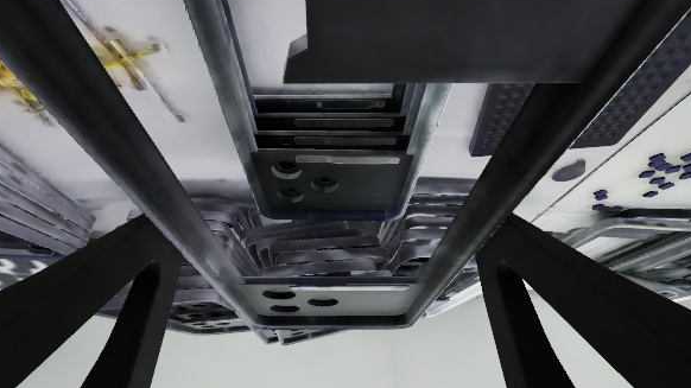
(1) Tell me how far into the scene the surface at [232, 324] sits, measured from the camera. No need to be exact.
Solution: Maybe 0.34 m.
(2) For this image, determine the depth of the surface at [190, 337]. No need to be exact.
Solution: Somewhere near 0.47 m.
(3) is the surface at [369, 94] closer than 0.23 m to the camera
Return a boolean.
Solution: True
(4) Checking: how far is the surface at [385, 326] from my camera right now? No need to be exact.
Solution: The camera is 0.17 m from the surface at [385, 326].
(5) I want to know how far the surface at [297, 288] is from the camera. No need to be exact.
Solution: Close to 0.13 m.
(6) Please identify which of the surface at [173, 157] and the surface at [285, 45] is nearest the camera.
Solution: The surface at [285, 45], I think.
